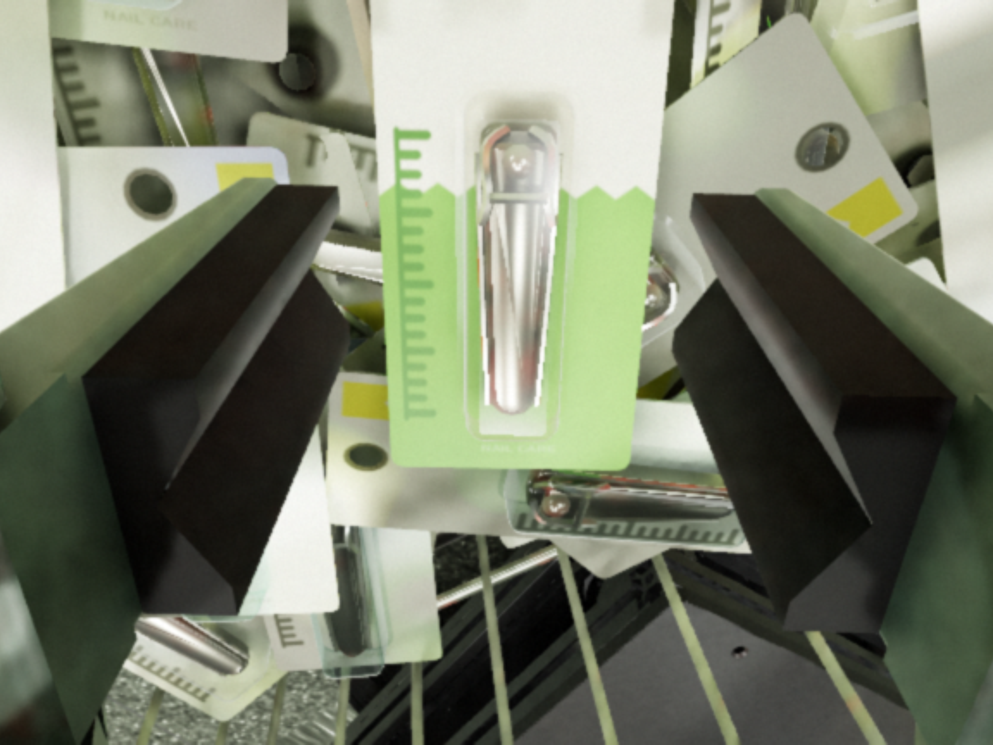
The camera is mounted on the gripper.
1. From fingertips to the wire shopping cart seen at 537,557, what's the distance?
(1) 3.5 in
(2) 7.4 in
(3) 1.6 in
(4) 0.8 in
2
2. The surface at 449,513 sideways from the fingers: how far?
left 0.6 in
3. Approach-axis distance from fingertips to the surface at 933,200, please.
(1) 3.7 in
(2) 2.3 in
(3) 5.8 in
1
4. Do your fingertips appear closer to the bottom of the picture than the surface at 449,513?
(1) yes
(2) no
2
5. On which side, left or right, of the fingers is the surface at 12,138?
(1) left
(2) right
1
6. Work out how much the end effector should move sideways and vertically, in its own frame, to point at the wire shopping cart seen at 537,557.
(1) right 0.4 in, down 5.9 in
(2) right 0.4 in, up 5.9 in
1
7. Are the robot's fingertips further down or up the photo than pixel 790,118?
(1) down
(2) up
1
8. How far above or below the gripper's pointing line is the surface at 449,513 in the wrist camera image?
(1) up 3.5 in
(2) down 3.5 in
2
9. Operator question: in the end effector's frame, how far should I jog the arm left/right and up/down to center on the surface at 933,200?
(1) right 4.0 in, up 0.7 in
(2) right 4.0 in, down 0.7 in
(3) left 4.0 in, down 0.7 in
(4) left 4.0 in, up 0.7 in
2
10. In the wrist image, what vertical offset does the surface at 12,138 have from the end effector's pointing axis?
up 0.3 in
